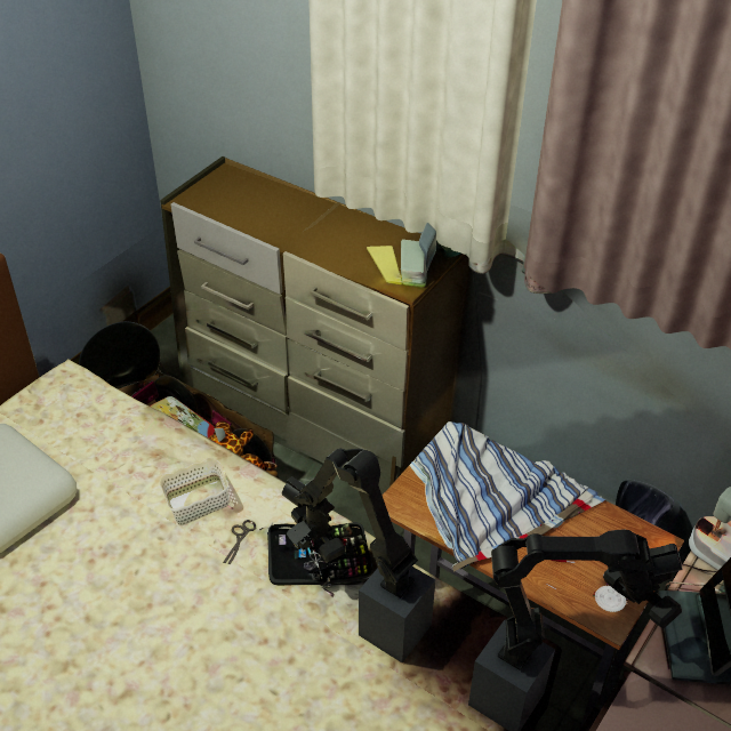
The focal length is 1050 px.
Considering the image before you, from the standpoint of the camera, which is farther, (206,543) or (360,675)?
(206,543)

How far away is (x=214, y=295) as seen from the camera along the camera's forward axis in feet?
12.298

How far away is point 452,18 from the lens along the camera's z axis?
2.879m

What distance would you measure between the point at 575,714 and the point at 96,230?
244.4 cm

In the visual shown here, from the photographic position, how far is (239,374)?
3914 mm

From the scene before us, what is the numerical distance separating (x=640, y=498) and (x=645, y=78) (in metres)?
1.498

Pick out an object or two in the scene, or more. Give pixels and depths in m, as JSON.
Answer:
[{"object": "chest drawer", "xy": [364, 392], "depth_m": 3.577}]

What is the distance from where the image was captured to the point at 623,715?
7.874 ft

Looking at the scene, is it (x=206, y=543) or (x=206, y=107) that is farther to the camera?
(x=206, y=107)

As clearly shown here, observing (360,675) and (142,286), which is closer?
(360,675)

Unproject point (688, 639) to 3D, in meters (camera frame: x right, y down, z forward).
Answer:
(0.782, 0.663, 2.533)

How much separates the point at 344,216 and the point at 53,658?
171.9 centimetres

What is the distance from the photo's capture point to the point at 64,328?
13.409 ft

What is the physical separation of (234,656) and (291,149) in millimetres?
1779

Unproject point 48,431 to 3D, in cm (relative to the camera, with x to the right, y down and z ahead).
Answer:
(-98.2, 20.3, 324.0)

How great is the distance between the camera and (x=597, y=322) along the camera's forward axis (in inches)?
130.58

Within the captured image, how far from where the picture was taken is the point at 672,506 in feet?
11.451

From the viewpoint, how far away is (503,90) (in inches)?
112.43
